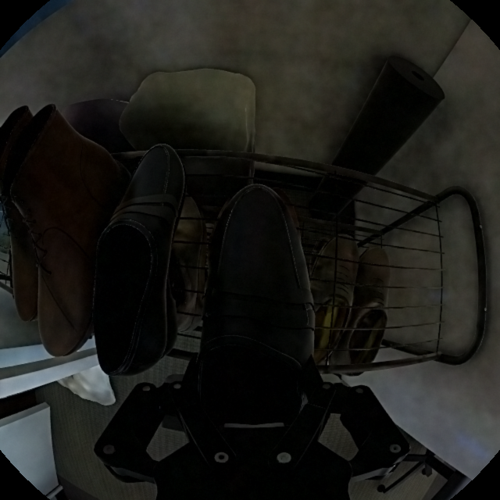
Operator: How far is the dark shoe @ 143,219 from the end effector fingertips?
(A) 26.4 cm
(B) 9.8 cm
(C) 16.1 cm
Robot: (C) 16.1 cm
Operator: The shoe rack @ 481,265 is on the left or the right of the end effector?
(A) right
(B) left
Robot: (A) right
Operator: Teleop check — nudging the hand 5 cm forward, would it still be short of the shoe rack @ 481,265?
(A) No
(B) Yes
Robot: (A) No
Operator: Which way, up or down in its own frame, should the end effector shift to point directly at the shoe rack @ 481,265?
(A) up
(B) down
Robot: (A) up
